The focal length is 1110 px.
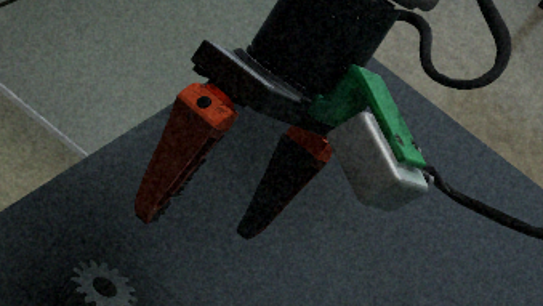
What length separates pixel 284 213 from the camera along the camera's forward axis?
33.81 inches

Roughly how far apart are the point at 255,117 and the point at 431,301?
21.6 cm

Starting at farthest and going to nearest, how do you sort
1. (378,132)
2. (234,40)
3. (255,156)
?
(234,40) → (255,156) → (378,132)

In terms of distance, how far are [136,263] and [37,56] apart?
3.337 feet

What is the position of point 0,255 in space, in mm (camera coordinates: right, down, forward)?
(-159, 60, 646)

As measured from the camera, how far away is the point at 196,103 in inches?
21.04

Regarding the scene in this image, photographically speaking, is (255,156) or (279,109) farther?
(255,156)

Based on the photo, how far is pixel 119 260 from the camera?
0.70m

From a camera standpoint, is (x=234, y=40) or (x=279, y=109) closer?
(x=279, y=109)

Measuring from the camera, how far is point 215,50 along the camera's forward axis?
54.1 centimetres

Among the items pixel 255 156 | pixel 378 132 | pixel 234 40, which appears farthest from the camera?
pixel 234 40

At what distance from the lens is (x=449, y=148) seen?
1132 millimetres

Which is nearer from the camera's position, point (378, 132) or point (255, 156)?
point (378, 132)

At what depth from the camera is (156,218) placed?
0.55 m

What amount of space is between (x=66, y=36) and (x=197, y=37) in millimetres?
215

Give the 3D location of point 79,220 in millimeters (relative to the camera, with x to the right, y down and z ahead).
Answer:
(-124, 44, 712)

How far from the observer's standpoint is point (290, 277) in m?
0.80

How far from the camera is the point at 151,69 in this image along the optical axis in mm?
1606

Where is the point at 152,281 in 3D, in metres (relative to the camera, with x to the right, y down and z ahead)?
(-0.076, 0.082, 0.707)

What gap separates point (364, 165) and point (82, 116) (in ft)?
3.91

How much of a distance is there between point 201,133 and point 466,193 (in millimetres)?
586

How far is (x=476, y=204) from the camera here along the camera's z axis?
598 mm

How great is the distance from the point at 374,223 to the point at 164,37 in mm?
733
